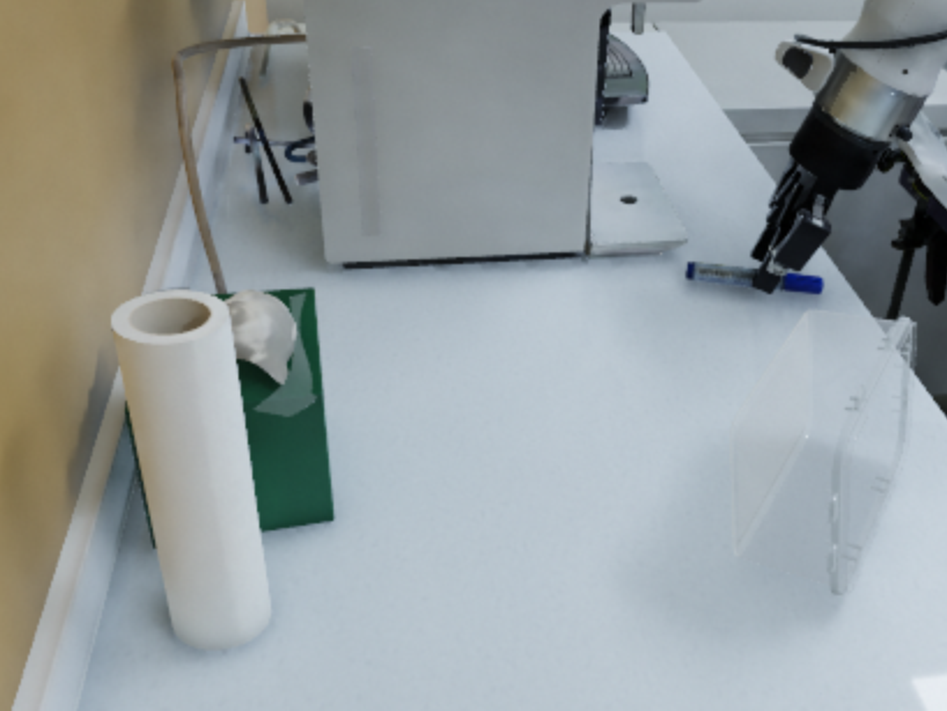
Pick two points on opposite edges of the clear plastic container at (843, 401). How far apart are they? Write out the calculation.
Physical span ~ 18.4 cm
Edge pixels: (770, 566), (866, 317)
Span in pixels = sqrt((866 - 770)**2 + (566 - 317)**2) = 267 px
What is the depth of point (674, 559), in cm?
71.3
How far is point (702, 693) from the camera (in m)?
0.623
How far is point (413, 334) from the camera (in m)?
0.917
